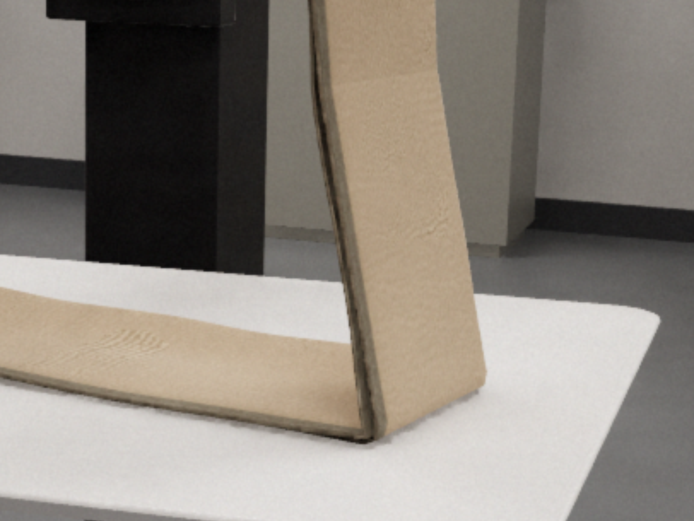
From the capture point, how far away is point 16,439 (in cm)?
109.5

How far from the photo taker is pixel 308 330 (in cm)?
139.1

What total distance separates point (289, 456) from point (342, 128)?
0.189 metres

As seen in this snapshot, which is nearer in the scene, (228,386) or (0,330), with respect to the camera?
(228,386)

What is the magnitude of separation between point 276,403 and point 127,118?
900mm

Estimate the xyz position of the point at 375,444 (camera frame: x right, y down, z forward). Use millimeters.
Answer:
(16, 107, 1108)

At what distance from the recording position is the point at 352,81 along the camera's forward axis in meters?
1.110

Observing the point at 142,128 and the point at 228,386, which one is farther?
the point at 142,128

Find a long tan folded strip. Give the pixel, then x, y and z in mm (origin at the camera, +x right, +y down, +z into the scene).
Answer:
(424, 335), at (47, 46, 1160)

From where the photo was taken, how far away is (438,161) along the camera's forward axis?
1.203 metres

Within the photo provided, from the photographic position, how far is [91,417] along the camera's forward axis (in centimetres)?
114.6

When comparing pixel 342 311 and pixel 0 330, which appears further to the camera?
pixel 342 311

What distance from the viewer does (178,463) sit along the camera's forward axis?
1059 mm

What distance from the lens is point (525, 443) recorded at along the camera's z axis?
3.677 feet

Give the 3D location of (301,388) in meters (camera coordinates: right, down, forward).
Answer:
(-0.028, 0.080, 1.198)

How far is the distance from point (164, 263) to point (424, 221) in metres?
0.879

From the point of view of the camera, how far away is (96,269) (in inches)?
62.61

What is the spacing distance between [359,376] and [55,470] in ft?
0.593
